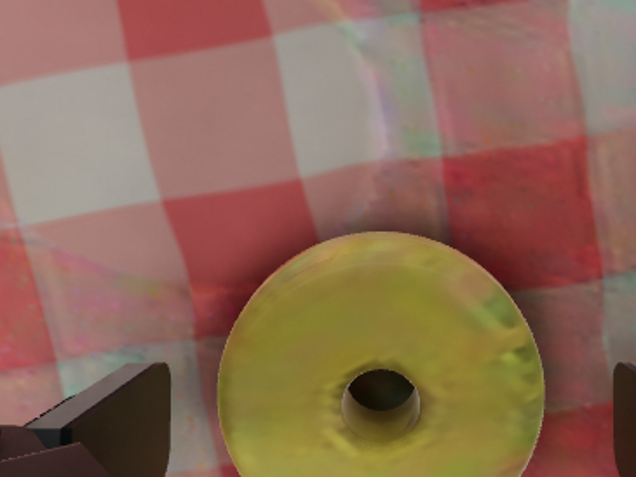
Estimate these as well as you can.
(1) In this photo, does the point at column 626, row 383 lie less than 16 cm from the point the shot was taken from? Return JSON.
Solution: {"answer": true}
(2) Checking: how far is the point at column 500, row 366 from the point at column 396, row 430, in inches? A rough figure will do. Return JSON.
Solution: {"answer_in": 1}
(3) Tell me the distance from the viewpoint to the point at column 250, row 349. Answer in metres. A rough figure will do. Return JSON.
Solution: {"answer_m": 0.13}
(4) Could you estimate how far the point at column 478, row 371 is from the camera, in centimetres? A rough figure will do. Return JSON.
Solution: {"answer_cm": 12}
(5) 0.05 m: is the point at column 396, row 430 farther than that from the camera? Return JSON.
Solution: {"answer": true}
